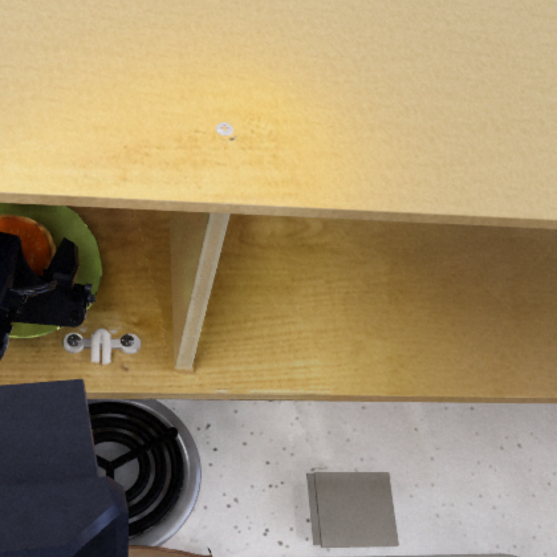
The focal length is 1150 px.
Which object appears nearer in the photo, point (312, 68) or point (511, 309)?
point (312, 68)

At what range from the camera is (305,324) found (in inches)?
26.51

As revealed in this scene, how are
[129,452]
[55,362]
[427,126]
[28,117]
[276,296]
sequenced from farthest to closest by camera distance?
1. [129,452]
2. [276,296]
3. [55,362]
4. [427,126]
5. [28,117]

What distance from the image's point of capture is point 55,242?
66.9 centimetres

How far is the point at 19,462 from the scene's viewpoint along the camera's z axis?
22.9 centimetres

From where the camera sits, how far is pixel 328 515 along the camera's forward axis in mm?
868

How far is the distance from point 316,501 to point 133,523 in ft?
0.460

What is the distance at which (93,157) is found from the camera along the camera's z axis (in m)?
0.492

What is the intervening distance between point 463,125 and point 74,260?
0.706 ft

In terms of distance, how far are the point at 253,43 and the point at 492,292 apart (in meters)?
0.250

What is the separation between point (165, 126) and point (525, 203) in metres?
0.166

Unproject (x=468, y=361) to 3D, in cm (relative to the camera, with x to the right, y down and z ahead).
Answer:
(11.3, 4.9, 68.0)

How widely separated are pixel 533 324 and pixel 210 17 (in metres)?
0.287

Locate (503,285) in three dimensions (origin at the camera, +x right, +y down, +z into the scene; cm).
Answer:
(14.0, 0.5, 71.6)

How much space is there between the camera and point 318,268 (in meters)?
0.697

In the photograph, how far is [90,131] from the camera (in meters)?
0.500

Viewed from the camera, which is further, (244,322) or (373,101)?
(244,322)

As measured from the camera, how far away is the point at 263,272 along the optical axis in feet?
2.258

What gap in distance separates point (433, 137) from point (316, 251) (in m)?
0.182

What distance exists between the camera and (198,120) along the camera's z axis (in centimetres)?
51.5

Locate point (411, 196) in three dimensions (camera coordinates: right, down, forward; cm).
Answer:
(5.9, -3.6, 51.3)

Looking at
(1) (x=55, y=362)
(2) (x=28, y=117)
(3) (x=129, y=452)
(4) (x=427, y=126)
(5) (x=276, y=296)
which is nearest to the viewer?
(2) (x=28, y=117)

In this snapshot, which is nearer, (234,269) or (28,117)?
(28,117)
